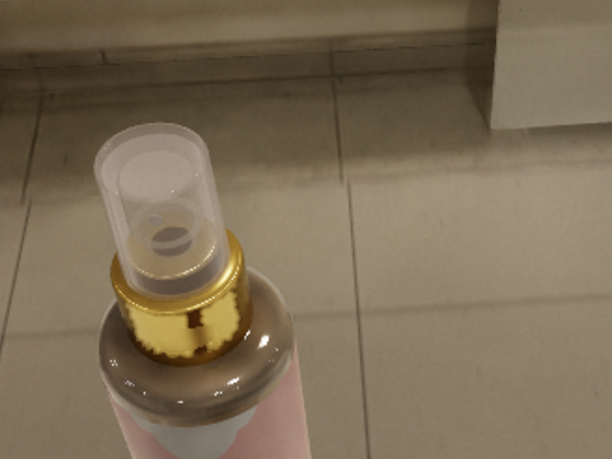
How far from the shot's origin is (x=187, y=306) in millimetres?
203

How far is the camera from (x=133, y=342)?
8.57 inches

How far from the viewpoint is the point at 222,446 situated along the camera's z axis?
0.22 meters

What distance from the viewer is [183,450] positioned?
0.731 ft

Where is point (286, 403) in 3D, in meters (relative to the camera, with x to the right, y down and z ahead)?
(-0.004, 0.038, 0.229)

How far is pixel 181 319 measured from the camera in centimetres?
20.4

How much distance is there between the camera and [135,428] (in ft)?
0.74

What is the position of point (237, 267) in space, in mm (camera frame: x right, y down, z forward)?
(-13, 8, 209)

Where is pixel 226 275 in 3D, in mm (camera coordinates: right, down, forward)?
(-15, 9, 208)

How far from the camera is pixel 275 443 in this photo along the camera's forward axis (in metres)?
0.23

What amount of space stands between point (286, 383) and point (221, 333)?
0.02 meters

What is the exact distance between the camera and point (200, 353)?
212mm

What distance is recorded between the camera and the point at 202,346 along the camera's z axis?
211 millimetres
